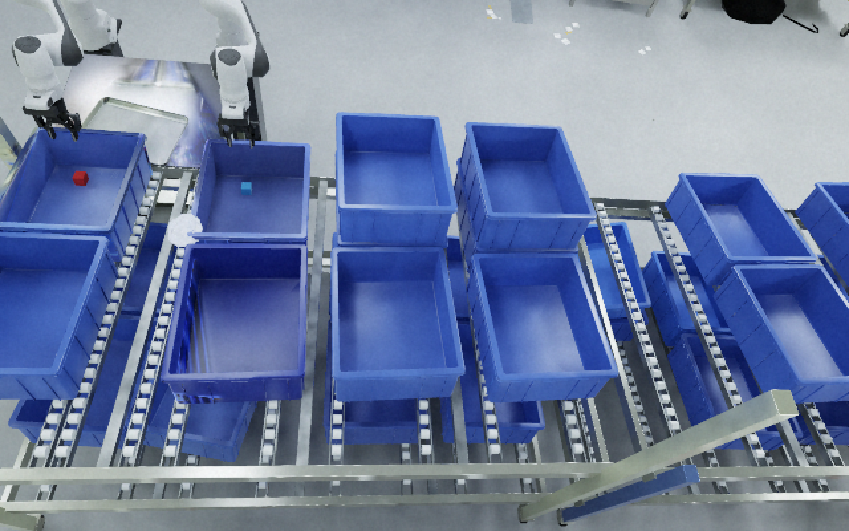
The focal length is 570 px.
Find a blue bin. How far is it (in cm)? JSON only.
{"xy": [254, 298], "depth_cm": 185.9}
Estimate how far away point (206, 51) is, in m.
3.501
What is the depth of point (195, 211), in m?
1.836
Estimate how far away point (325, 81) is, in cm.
351.7
